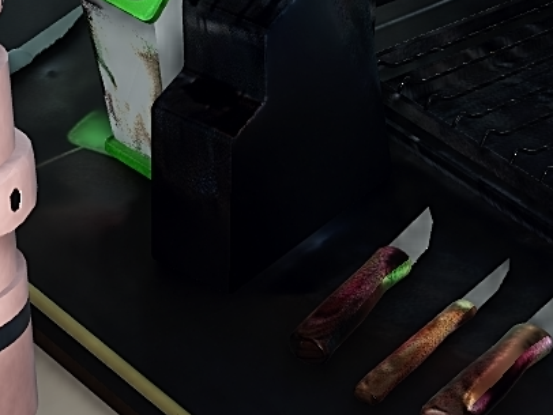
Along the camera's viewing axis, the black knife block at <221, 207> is 1.32 m out.
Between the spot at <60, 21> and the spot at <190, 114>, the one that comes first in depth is the spot at <190, 114>.
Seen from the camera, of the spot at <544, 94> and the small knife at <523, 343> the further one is the spot at <544, 94>.
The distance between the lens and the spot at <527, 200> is 1.44 m.
